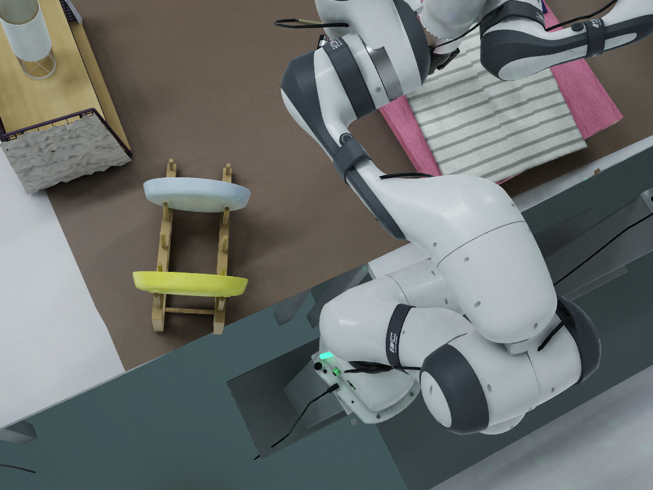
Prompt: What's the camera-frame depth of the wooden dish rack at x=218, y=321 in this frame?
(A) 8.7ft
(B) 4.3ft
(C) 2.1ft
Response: B

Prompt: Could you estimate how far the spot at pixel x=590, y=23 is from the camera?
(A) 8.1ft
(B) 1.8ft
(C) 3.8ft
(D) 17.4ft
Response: C

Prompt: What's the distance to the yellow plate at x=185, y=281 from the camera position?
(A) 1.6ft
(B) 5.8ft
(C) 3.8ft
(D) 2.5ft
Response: C

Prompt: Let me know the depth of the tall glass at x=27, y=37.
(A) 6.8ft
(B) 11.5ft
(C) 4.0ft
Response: C

